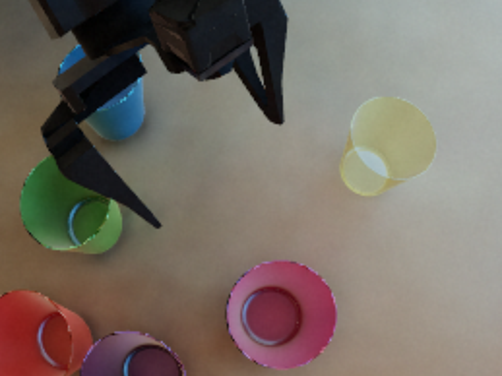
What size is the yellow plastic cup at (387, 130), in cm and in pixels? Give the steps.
Real size ≈ 8.3 cm
Opposite edges: (387, 97), (387, 191)
Size in the image = 191 − 97 = 94 px
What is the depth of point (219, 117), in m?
0.42
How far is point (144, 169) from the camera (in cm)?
38.9
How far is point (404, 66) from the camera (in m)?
0.49
